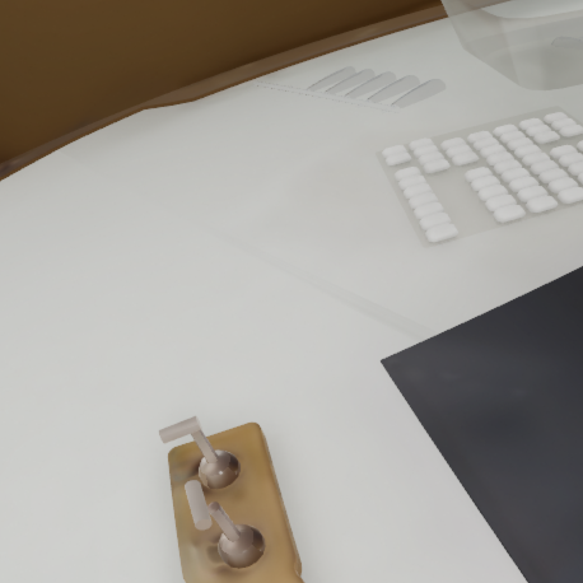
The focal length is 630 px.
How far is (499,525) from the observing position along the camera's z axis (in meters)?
0.108

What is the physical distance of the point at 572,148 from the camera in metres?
0.209

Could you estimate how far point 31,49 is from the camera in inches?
15.16

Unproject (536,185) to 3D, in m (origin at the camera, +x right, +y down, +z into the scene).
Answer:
(0.082, -0.036, 0.197)

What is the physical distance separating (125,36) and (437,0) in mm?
235

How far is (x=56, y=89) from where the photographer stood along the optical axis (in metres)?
0.402

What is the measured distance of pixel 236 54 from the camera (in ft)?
1.385

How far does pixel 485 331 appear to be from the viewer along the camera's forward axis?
151 millimetres

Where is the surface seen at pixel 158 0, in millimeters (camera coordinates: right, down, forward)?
(-95, -197, 392)

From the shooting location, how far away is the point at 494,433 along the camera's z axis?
0.126 metres

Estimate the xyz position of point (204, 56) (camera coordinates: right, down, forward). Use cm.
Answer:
(-6.4, -16.4, 41.8)

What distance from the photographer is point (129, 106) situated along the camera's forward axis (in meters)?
0.421

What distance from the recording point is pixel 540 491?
0.111 metres
